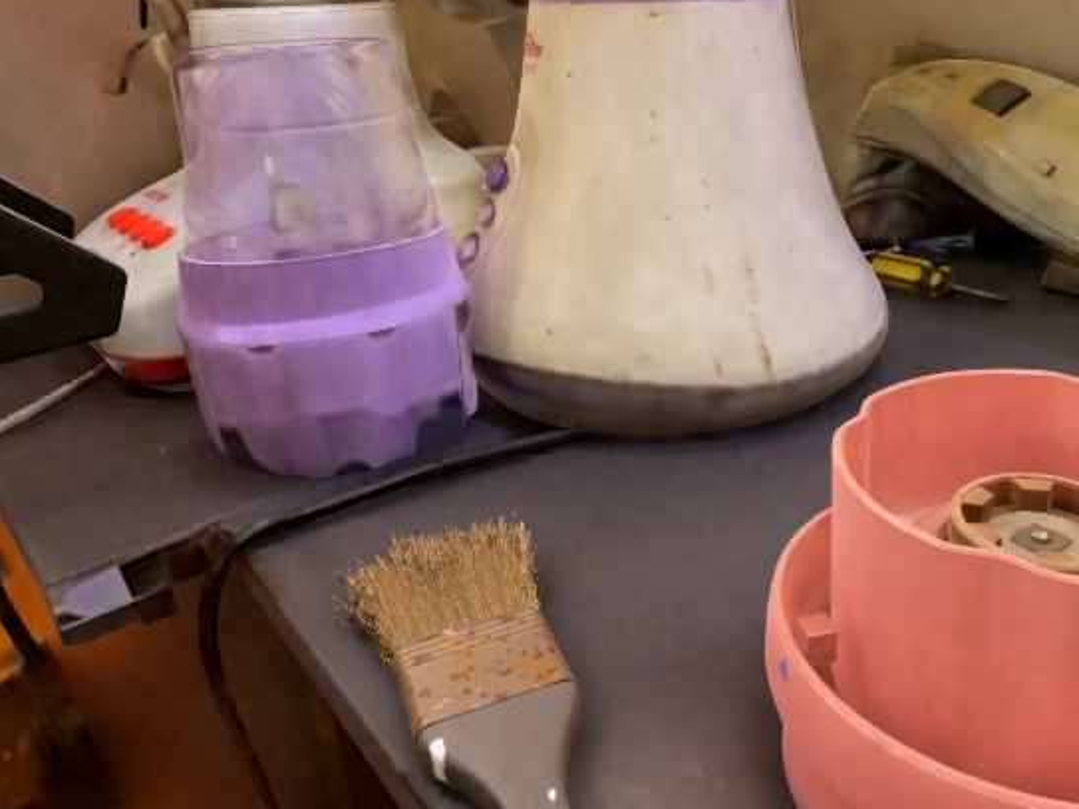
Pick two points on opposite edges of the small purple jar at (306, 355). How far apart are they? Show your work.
Real size ≈ 10.4 cm
Endpoints: (188, 370), (464, 337)
Apparent size = √((464 − 188)² + (370 − 337)²) = 278 px
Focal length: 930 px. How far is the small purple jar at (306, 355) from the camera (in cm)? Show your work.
Distance from the camera = focal length × real size ÷ apparent size = 930 × 10.4 ÷ 278 = 34.8 cm
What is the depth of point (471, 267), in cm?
39.7
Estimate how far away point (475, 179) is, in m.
0.490
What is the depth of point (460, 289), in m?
0.365
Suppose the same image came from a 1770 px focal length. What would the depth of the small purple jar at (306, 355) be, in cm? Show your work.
Distance from the camera = focal length × real size ÷ apparent size = 1770 × 10.4 ÷ 278 = 66.2 cm
